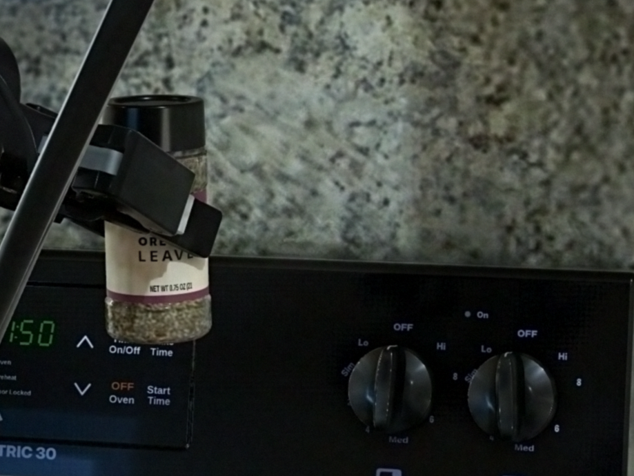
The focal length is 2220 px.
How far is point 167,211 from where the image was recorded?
0.873 meters

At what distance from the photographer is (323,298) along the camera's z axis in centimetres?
130.9

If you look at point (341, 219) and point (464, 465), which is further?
point (341, 219)

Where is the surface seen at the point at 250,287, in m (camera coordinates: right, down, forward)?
(-0.040, 0.029, 1.320)

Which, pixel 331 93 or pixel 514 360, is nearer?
pixel 514 360

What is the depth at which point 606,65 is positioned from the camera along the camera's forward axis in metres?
1.323

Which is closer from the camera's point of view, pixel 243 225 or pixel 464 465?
pixel 464 465

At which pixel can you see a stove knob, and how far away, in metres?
[394,401], 1.272 metres

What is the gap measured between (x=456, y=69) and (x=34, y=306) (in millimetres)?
294

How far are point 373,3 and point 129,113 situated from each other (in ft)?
1.488

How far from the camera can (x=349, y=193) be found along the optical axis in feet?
4.508

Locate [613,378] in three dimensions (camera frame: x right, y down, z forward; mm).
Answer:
(169, 80, 1267)

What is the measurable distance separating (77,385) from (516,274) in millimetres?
274

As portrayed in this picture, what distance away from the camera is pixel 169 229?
87.7 centimetres

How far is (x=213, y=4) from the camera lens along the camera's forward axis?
1373 millimetres

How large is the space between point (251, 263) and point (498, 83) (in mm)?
185

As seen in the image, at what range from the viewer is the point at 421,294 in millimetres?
1296

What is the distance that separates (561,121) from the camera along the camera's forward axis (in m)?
1.335
